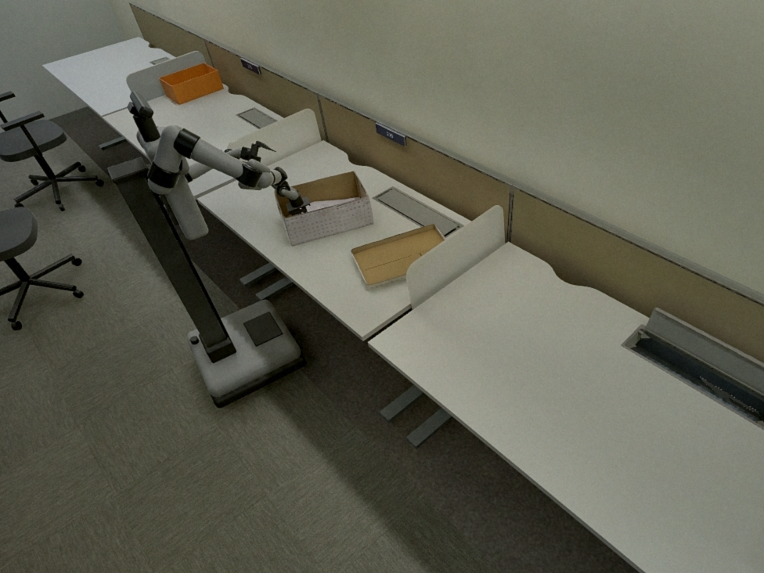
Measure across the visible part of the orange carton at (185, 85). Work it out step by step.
True span ≈ 37.9 cm
Edge pixels: (165, 92), (219, 74)
Span in the image = √((219 − 165)² + (92 − 74)²) = 57 px
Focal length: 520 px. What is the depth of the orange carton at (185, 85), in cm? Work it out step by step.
Distance = focal length × true span ÷ span in the image = 520 × 37.9 ÷ 57 = 345.8 cm
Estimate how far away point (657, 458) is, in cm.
154.1
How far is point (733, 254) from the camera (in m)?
1.63
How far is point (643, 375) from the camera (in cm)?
175.0
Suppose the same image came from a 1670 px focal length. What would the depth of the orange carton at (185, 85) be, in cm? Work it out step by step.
Distance = focal length × true span ÷ span in the image = 1670 × 37.9 ÷ 57 = 1110.4 cm
